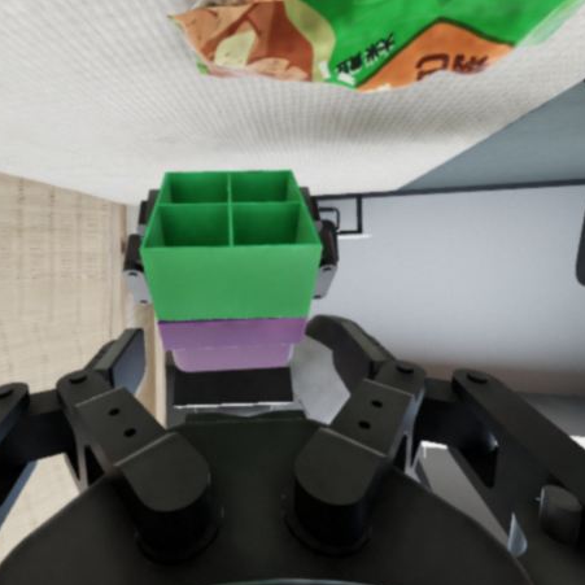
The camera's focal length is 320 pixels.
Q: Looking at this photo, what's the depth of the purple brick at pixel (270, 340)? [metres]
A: It's about 0.146 metres away.
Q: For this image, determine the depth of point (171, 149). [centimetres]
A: Somewhere near 37.6 centimetres.
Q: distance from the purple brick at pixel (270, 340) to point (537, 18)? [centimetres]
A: My estimate is 17.4 centimetres.
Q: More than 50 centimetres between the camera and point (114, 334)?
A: Yep.
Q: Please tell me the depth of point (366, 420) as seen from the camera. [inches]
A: It's 3.1 inches away.
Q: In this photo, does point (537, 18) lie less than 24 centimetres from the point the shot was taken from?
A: Yep.
